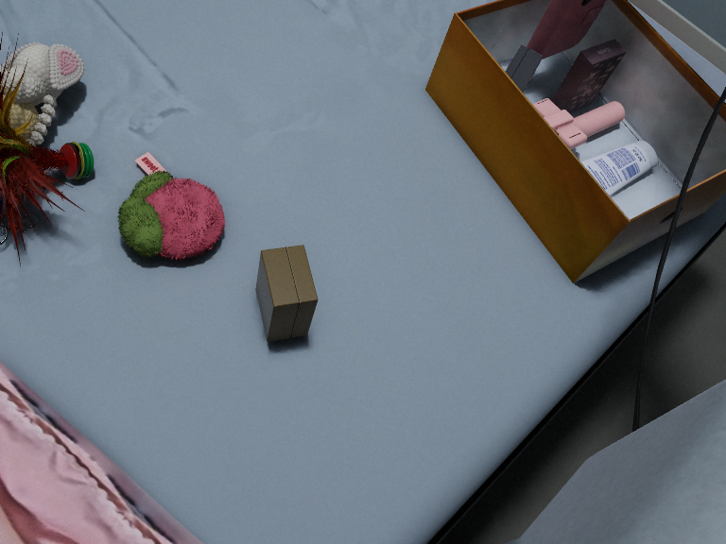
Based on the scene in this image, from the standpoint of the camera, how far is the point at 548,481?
1115mm

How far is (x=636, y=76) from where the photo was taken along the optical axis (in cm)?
86.7

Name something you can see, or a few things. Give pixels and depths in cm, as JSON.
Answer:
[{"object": "small brown box", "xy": [277, 269], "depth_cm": 63.4}, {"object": "dark brown spotted box", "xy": [590, 76], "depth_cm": 83.6}]

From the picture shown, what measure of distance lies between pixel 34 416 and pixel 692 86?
0.737 metres

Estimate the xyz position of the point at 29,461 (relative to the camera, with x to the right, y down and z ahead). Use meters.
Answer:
(-0.252, 0.143, 0.556)

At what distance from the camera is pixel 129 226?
2.211ft

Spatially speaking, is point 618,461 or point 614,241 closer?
point 618,461

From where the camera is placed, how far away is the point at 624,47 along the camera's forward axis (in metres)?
0.867

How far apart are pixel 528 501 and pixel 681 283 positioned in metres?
0.545

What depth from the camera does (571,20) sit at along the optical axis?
81.1cm

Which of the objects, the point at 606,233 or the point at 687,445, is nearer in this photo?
the point at 687,445

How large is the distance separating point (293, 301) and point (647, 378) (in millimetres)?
840

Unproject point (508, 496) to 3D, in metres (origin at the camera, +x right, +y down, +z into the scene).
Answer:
(0.215, 0.333, 1.090)

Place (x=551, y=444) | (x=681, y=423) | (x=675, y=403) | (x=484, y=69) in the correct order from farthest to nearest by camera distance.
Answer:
(x=675, y=403) > (x=551, y=444) > (x=484, y=69) > (x=681, y=423)

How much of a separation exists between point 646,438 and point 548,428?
32.31 inches

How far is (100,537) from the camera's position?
0.546 meters

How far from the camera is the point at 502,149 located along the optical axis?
79.4 cm

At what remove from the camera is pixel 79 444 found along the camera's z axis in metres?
0.593
